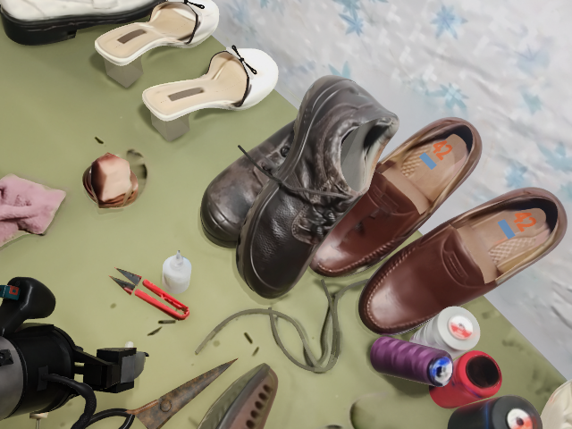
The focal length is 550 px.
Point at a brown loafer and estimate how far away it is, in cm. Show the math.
Location: (483, 247)
Endpoints: (358, 311), (564, 208)
Apparent size = √((564 − 358)² + (311 − 208)²) = 230 px
Real size ≈ 27.8 cm
Depth = focal length × real size ÷ apparent size = 550 × 27.8 ÷ 230 = 66.5 cm
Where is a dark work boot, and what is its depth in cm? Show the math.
Location: (284, 210)
Endpoints: (235, 256), (363, 88)
Apparent size = √((363 − 235)² + (256 − 88)²) = 211 px
Real size ≈ 26.0 cm
Depth = focal length × real size ÷ apparent size = 550 × 26.0 ÷ 211 = 67.8 cm
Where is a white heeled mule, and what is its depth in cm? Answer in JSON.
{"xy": [172, 15], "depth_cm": 94.6}
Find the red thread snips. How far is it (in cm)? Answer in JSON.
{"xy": [142, 294], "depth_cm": 70.5}
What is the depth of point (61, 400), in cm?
49.3
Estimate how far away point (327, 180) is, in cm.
62.8
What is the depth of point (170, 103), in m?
0.783
